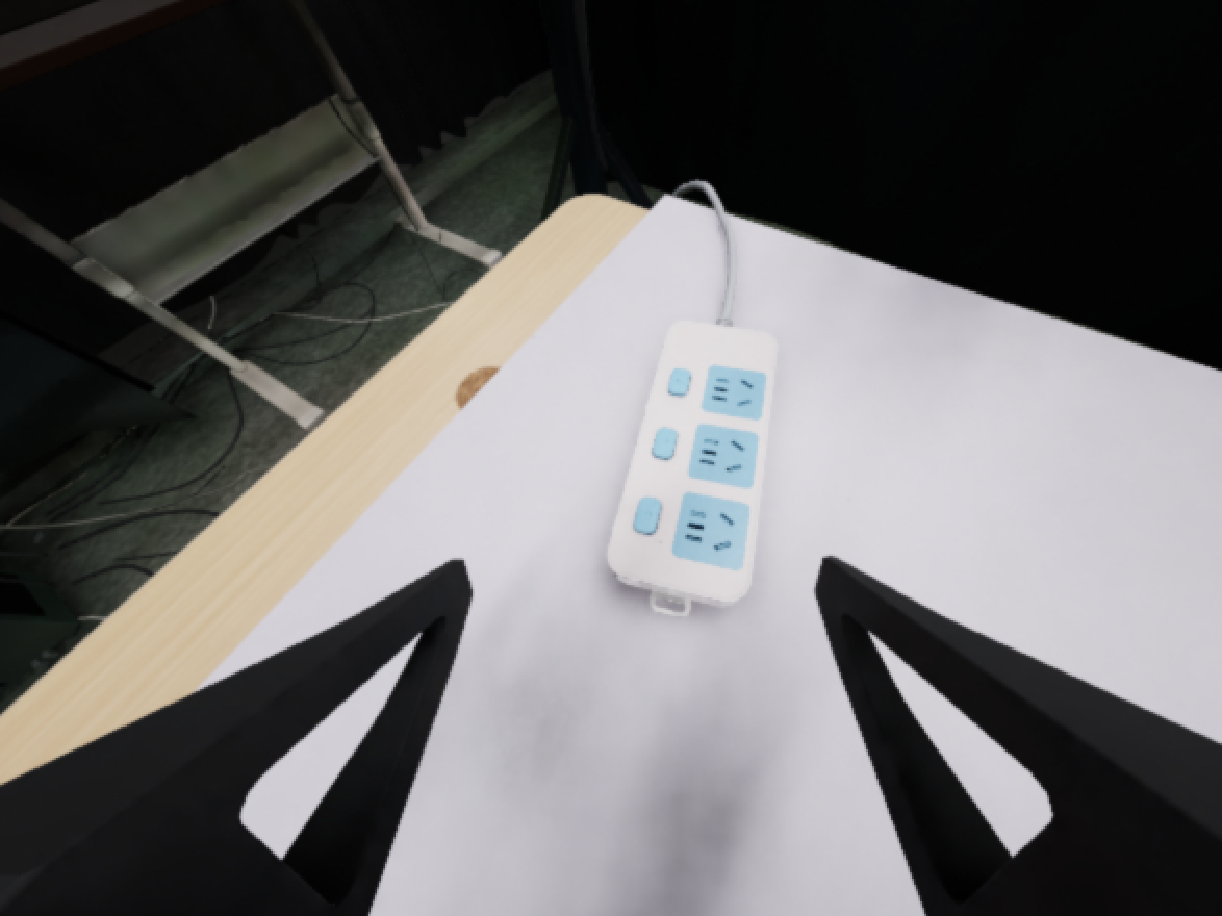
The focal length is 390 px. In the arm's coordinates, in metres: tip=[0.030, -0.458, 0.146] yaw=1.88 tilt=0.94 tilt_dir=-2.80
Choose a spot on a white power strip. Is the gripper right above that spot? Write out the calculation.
White power strip: pixel (683, 529)
Spot straight below the gripper: (651, 605)
Offset right in the image: about 0.017 m
Offset up in the image: about 0.032 m
Image right, in the arm's axes = (cos(yaw), sin(yaw)) = (cos(1.88), sin(1.88)) = (-0.304, 0.953)
Image up, in the arm's axes = (-sin(yaw), cos(yaw)) = (-0.953, -0.304)
Move = offset right * image right + offset up * image up = 0.017 * (-0.304, 0.953) + 0.032 * (-0.953, -0.304) = (-0.036, 0.006) m
New position = tip + move = (0.030, -0.458) + (-0.036, 0.006) = (-0.006, -0.452) m
Distance to move = sqrt((-0.036)^2 + 0.006^2) = 0.036 m
Lined up (within 0.02 m)? 0.036 >= 0.02, so no
